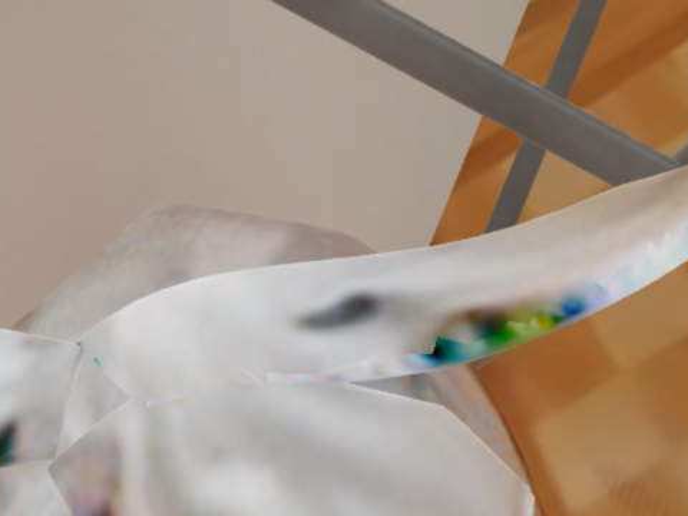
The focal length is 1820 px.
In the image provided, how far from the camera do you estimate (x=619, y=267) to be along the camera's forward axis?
0.41 meters

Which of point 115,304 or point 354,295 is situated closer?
point 354,295

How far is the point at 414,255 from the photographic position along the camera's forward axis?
430 millimetres

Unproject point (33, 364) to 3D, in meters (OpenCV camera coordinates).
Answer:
(-0.073, 0.025, 0.428)

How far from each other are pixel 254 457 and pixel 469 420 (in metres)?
0.08

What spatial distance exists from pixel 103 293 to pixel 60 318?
19 millimetres

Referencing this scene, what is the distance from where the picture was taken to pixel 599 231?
420 mm

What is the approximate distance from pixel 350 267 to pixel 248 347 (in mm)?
32

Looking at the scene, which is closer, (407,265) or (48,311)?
(407,265)

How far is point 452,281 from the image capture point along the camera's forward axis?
42.4 cm

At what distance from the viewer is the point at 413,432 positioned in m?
0.41

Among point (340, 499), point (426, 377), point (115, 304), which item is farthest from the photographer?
point (115, 304)

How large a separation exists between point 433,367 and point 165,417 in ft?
0.20

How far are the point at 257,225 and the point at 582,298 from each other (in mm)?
99

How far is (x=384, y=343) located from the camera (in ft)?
1.36

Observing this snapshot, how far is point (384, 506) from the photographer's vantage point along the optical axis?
40.3 cm

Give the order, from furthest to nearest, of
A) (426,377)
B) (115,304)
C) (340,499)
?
(115,304) > (426,377) > (340,499)

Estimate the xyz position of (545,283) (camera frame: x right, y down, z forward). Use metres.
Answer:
(0.046, 0.006, 0.418)

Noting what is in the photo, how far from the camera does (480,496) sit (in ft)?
1.32

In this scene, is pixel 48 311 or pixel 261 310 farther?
pixel 48 311

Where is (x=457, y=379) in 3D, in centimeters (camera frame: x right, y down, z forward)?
(2.9, 3.1, 46.7)

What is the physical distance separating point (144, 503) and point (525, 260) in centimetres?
10.4

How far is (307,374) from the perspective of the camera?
41.4cm
